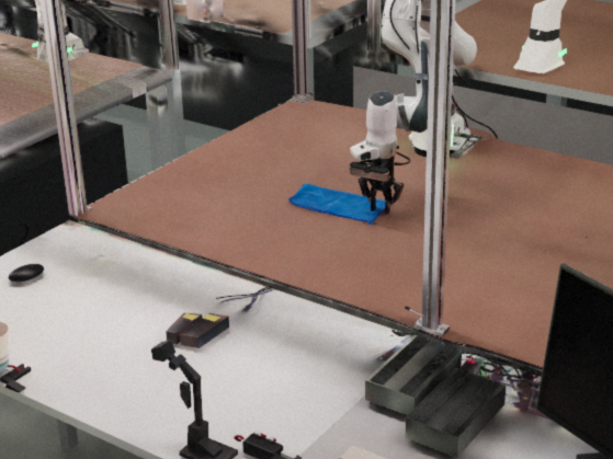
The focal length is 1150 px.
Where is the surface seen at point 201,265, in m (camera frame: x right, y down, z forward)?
(-0.291, 0.100, 3.189)

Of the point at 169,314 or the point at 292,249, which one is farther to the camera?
the point at 292,249

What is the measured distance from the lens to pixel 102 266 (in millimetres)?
3196

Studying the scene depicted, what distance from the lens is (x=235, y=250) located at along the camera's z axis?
3.24 meters

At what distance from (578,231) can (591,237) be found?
4.6 centimetres

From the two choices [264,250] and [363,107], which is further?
[363,107]

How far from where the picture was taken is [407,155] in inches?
149.92

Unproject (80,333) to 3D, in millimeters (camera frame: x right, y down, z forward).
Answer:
(-565, 260, 2890)

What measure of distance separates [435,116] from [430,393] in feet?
2.02

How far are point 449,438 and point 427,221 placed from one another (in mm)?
550

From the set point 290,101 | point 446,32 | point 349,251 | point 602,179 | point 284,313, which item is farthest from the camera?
point 290,101

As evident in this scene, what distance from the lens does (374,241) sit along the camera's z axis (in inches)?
128.68

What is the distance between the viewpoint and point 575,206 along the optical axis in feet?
11.29

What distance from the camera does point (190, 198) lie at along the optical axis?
11.628ft

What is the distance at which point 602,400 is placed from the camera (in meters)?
2.17

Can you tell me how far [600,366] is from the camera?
216.3 cm

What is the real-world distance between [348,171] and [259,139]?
0.41 meters
